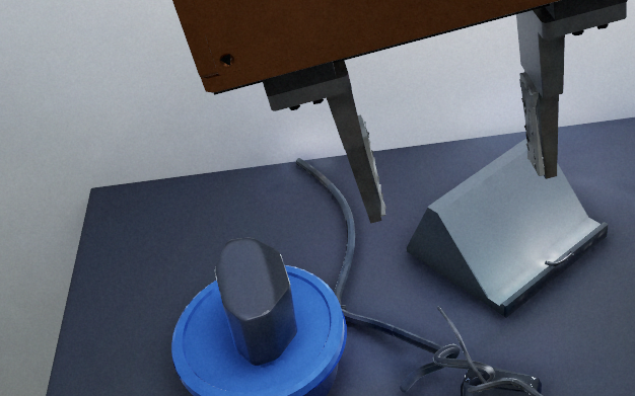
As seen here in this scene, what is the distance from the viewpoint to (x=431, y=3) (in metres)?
0.27

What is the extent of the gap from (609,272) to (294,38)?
317 millimetres

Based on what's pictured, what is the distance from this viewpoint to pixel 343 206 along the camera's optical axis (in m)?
0.58

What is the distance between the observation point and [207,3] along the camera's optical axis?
0.849ft

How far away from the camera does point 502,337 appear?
48.8 cm

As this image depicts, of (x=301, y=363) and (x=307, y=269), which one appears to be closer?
(x=301, y=363)

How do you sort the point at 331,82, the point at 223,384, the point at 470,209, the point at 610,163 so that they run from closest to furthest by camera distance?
the point at 331,82
the point at 223,384
the point at 470,209
the point at 610,163

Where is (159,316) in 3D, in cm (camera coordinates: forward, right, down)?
(53.1, -9.6, 7.2)

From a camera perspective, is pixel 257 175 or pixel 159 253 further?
pixel 257 175

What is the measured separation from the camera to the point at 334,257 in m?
0.55

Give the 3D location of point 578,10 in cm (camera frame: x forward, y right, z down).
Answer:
(28.0, 8.3, -6.0)

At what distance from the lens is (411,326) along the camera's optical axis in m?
0.50

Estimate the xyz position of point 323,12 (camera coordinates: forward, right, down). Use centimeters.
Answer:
(26.5, 0.2, -5.6)

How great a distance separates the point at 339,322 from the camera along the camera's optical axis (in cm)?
46.7

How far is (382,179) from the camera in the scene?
0.60 m

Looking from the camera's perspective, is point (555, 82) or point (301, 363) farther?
point (301, 363)

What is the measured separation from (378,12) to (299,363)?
23.3 cm

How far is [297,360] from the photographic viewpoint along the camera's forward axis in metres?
0.45

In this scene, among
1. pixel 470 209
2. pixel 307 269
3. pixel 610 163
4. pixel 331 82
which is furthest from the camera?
pixel 610 163

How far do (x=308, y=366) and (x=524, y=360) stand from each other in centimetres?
11.9

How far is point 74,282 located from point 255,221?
12.4 cm

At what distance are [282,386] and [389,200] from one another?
18.8cm

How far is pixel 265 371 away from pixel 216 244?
0.14 metres
